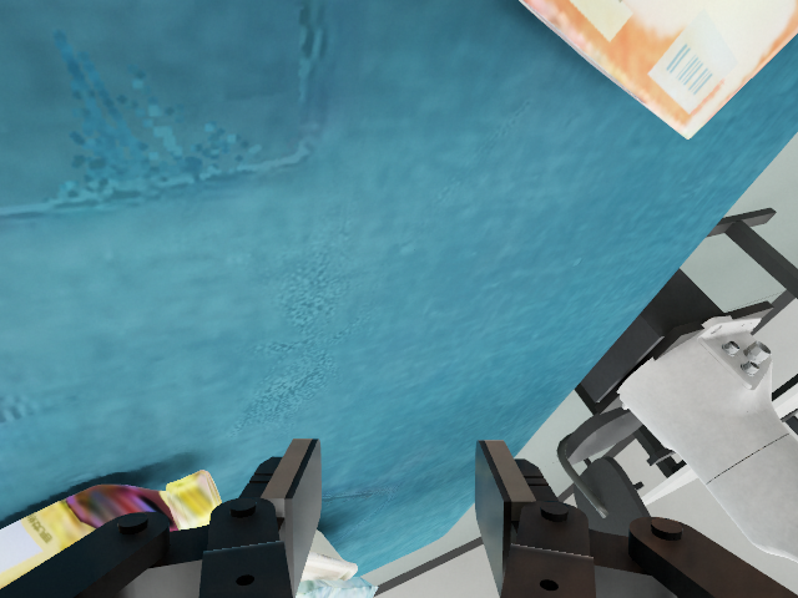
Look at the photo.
What lateral correction lines the TCP up with the point at column 665, row 11 (mm)? Say it as you would aloud.
Answer: right eighty-six millimetres
Lateral shift needed to align the end effector with the point at column 764, row 21 (mm)? Say it as you would aloud.
Answer: right one hundred thirty-six millimetres
Along the gripper's axis, how far is the point at column 764, row 21 ahead of the jaws (mm)? Say it as you would aloud.
Answer: eighty-eight millimetres
Tell me how far into the scene the point at column 665, row 11 sits, measured from the camera. (Unit: mm) Say it as you would aloud.
Answer: one hundred eighty-seven millimetres
